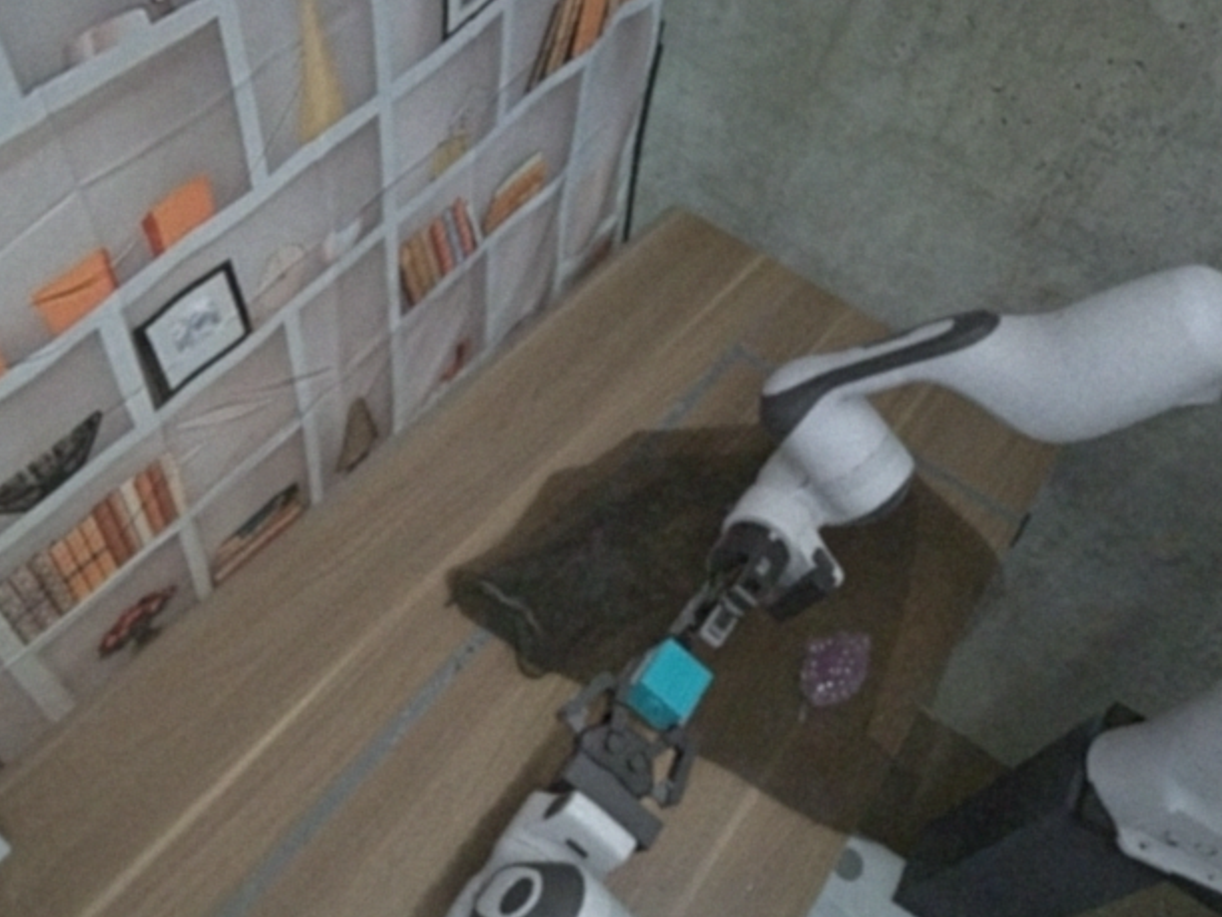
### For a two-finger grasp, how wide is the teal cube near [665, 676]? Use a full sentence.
The width of the teal cube near [665, 676] is 3 inches.

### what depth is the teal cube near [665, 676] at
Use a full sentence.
Seen from the camera, the teal cube near [665, 676] lies at a depth of 35 inches.

